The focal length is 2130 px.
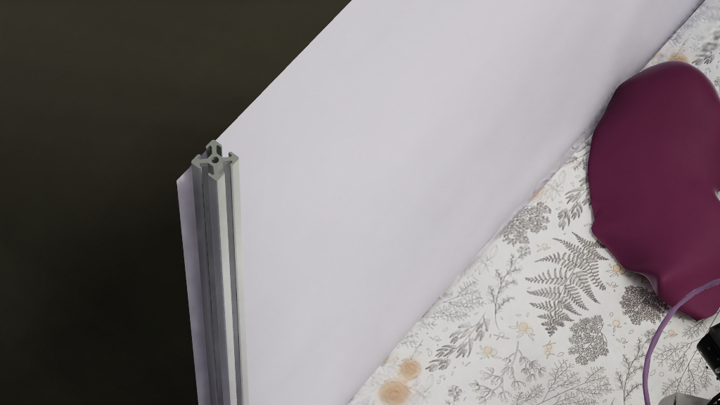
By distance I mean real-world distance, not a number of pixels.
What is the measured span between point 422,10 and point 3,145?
1.842 m

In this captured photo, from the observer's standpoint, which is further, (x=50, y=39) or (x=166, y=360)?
(x=50, y=39)

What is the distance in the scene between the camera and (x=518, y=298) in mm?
2819

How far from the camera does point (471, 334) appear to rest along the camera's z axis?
2.791 metres

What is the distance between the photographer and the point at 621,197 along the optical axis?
2.873m

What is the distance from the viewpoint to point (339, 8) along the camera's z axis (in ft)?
13.028

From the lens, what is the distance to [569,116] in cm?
283.9

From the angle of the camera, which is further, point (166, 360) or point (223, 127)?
point (223, 127)

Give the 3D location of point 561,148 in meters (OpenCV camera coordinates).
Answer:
(0.274, -0.073, 2.904)

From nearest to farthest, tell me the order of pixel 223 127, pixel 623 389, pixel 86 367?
pixel 623 389, pixel 86 367, pixel 223 127

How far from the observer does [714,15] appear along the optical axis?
10.025 ft

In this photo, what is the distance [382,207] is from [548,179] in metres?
0.589

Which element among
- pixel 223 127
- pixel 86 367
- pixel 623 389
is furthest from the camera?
pixel 223 127

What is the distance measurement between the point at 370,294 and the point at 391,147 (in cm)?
31.2

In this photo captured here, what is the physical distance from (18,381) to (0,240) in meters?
0.274

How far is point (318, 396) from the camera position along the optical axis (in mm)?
2608

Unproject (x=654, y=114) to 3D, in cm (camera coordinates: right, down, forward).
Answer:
(40.0, -11.9, 289.5)

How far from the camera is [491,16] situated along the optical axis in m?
2.297

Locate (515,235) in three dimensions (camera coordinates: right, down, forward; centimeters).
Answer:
(20.9, 4.4, 286.7)

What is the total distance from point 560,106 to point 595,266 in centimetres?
23.0

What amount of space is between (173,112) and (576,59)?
1.301m

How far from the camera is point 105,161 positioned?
3793mm
